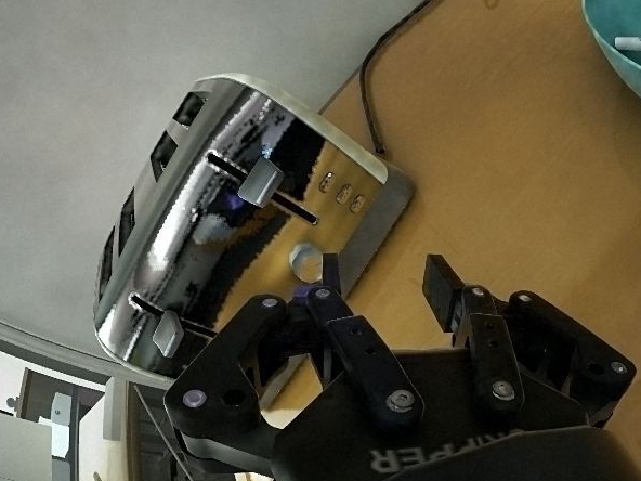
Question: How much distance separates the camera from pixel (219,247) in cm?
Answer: 24.7

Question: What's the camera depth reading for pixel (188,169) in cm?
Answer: 23.4

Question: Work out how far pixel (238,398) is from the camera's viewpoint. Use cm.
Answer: 8.0

